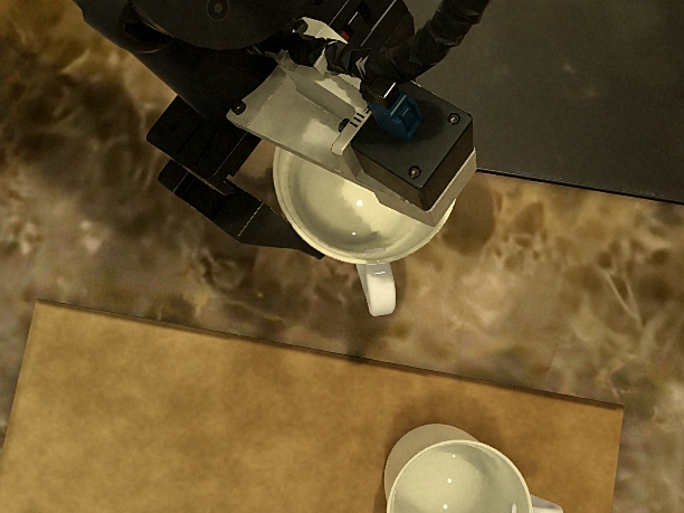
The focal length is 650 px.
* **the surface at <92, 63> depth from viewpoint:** 50.6 centimeters
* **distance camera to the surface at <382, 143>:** 20.9 centimeters
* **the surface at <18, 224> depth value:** 49.6 centimeters
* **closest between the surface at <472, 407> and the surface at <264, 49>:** the surface at <264, 49>
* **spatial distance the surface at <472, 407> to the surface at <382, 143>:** 32.7 centimeters
